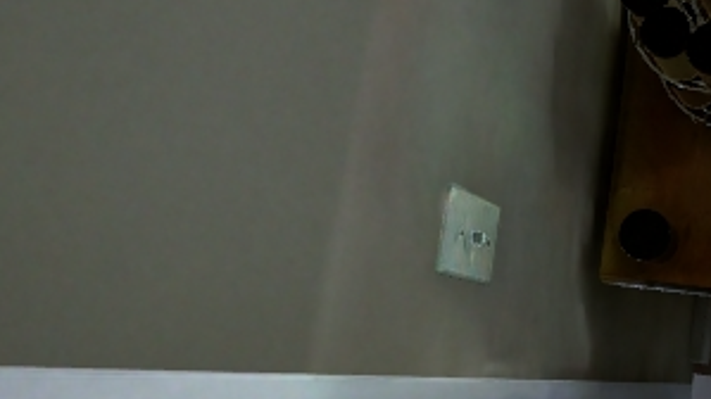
Input: Which is more close to camera, the spot at pixel (22,22) or the black cylinder at (643,243)?
A. the black cylinder at (643,243)
B. the spot at pixel (22,22)
Output: B
Input: Need depth of the spot at pixel (512,72) from the camera.
A. 3.367 metres
B. 1.689 metres
C. 0.847 metres
D. 0.425 metres
Output: C
Input: How much distance separates the camera from the spot at pixel (43,100)?
A. 0.212 metres
B. 0.112 metres
C. 0.059 metres
D. 0.403 metres
Output: D
Input: how far apart the black cylinder at (643,243) and the spot at pixel (512,72)
A. 0.063 metres
B. 0.133 metres
C. 0.030 metres
D. 0.281 metres
Output: D
Input: Is the spot at pixel (681,233) in front of the spot at pixel (167,236), as seen from the camera?
A. Yes
B. No
Output: B
Input: What is the depth value of the spot at pixel (267,93)?
A. 4.180 metres
B. 0.534 metres
C. 1.060 metres
D. 2.105 metres
Output: B
Input: depth from camera for the spot at pixel (329,155)
A. 0.303 metres
B. 0.596 metres
Output: B
